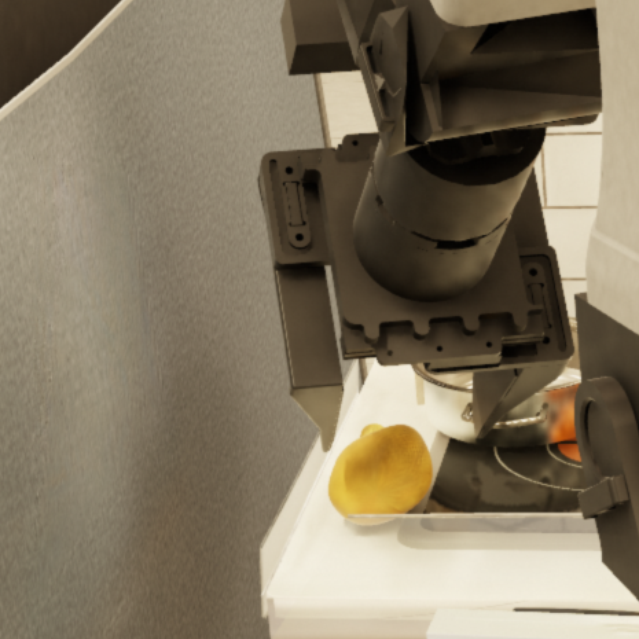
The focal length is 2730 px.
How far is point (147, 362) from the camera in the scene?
151.1 cm

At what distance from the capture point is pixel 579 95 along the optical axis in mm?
938

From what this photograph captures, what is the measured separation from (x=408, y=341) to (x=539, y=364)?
0.187 ft

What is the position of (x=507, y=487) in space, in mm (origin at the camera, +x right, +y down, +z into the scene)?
(83, 74, 1199)

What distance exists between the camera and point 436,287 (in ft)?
3.48

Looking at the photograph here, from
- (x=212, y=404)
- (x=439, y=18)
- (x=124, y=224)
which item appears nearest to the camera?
(x=439, y=18)

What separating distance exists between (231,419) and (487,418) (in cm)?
54.5

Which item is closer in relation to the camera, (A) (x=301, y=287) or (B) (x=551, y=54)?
(B) (x=551, y=54)

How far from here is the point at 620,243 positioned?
2.561 ft

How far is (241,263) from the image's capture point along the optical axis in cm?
172.5

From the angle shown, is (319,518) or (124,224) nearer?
(319,518)

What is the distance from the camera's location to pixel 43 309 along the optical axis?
1.34 meters

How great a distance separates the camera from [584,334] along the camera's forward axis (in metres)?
0.81

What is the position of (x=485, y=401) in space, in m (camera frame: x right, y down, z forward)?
(0.070, 0.035, 1.143)

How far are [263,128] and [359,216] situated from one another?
2.462 ft

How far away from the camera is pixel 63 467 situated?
1356 mm

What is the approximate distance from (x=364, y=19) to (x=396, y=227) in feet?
0.26

